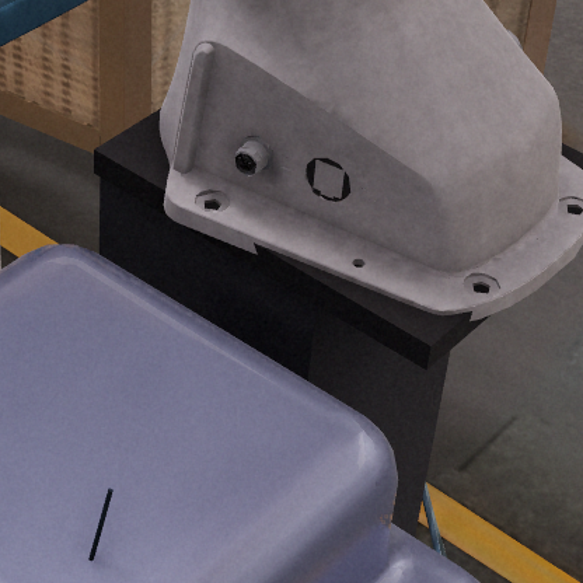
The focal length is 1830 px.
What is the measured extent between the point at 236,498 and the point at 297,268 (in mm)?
162

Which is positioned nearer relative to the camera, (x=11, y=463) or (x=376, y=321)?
(x=11, y=463)

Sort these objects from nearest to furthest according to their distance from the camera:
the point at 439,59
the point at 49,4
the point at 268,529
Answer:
1. the point at 268,529
2. the point at 439,59
3. the point at 49,4

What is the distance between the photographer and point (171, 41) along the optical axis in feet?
6.437

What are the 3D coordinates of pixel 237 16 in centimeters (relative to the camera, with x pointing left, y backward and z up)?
(2.4, -82.0, 12.3)

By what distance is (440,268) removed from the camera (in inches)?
32.70

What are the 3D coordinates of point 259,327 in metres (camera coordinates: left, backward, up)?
(0.016, -0.899, -0.018)

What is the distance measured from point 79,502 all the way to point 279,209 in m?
0.216

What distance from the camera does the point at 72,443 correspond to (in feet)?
2.350

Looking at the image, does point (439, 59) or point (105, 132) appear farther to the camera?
point (105, 132)

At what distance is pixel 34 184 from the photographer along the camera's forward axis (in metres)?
2.090

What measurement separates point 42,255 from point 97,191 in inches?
51.04

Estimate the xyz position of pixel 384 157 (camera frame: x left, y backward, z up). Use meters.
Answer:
(-0.041, -0.810, 0.059)

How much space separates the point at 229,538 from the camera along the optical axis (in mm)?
687

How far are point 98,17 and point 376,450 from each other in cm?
128.1

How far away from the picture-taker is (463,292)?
2.711 feet

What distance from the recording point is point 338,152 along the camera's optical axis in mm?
822

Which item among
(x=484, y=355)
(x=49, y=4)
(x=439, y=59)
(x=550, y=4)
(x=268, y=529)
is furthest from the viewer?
(x=550, y=4)

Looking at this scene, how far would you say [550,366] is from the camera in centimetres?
192.8

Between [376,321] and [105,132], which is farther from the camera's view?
[105,132]

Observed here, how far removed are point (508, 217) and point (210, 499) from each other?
0.721ft

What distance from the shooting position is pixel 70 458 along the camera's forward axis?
71.0 centimetres

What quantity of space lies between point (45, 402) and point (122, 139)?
0.204m
